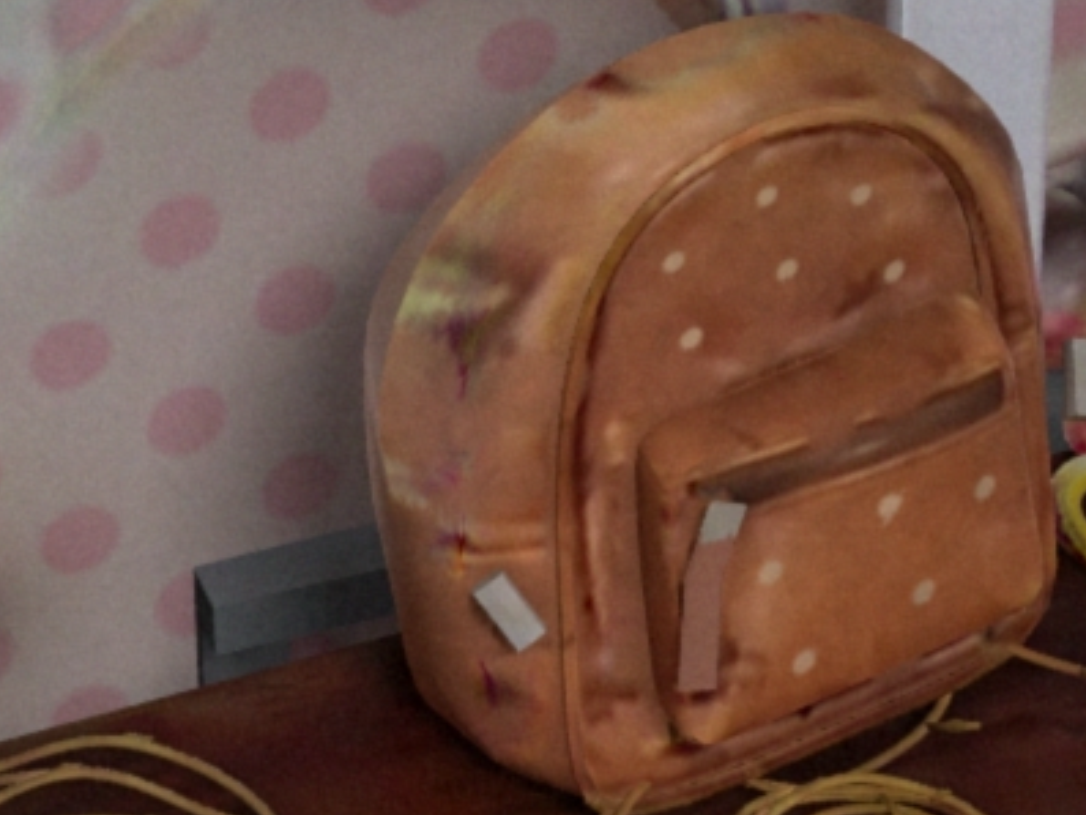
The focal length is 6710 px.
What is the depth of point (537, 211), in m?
1.904
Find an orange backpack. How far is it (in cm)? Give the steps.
Position in the image: (674, 283)
Endpoints: (640, 49), (783, 765)
Span in the image = sqrt((783 - 640)**2 + (765 - 49)**2) = 730 px
Real span ~ 22.0 cm
Depth = focal length * real span / span in the image = 6710 * 22.0 / 730 = 202.2 cm
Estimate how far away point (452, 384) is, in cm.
191.3
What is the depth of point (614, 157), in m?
1.902
